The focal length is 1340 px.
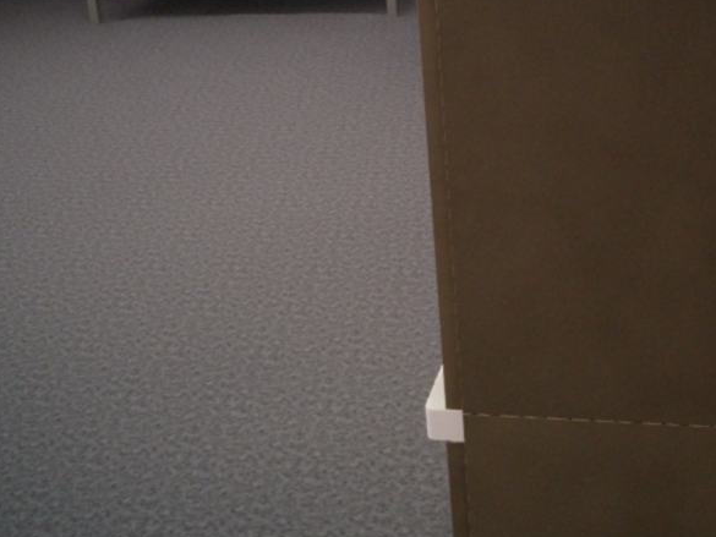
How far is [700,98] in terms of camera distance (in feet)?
1.86

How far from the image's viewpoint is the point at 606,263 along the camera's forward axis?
60.9 cm

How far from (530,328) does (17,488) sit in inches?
53.17

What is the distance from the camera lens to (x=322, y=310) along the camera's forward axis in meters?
2.27

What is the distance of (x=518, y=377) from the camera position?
0.65m

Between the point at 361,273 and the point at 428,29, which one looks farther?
the point at 361,273

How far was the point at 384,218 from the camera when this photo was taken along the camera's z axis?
2.62 meters

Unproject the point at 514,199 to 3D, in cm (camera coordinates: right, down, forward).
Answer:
(7.1, -3.1, 60.7)

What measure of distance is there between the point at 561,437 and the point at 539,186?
5.16 inches

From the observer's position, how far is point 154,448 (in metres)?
1.90

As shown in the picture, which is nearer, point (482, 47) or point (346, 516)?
point (482, 47)

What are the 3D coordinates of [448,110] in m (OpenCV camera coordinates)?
(0.040, -0.070, 0.597)

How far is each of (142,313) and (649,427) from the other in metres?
1.75

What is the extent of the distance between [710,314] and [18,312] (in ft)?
6.29

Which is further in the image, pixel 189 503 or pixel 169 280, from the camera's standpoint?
pixel 169 280

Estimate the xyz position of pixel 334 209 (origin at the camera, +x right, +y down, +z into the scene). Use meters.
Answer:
(-0.047, -0.118, 2.686)

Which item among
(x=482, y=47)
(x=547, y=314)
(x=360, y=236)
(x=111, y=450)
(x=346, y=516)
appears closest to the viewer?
(x=482, y=47)

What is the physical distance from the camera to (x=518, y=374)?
0.64 metres

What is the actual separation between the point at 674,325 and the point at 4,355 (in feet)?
5.79

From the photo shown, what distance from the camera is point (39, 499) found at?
5.922ft

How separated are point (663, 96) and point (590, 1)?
0.05 m

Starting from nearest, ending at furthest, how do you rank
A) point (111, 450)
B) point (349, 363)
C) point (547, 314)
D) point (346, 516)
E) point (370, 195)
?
point (547, 314), point (346, 516), point (111, 450), point (349, 363), point (370, 195)

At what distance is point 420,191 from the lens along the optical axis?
273.7 centimetres
